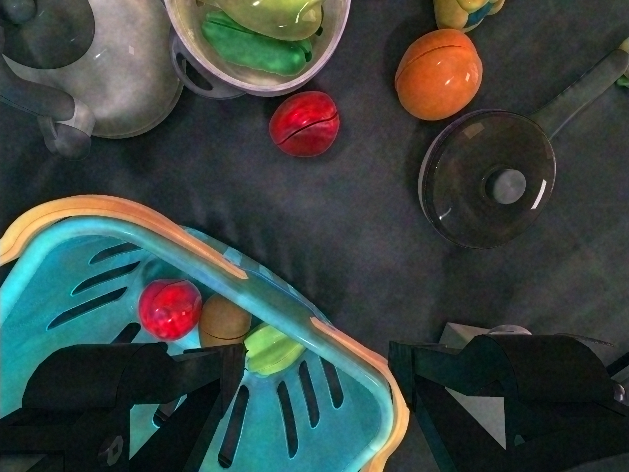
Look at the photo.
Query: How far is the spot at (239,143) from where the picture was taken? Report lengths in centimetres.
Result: 26.4 centimeters
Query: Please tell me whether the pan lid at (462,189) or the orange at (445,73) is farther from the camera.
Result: The pan lid
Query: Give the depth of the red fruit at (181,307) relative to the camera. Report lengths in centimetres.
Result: 25.2 centimeters
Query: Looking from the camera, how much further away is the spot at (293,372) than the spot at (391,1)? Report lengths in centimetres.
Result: 7.2 centimeters
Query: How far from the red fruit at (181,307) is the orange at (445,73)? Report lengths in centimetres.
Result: 26.8 centimeters
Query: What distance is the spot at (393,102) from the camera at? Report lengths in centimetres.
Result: 26.5 centimeters
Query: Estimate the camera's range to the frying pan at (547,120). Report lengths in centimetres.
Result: 25.2 centimeters
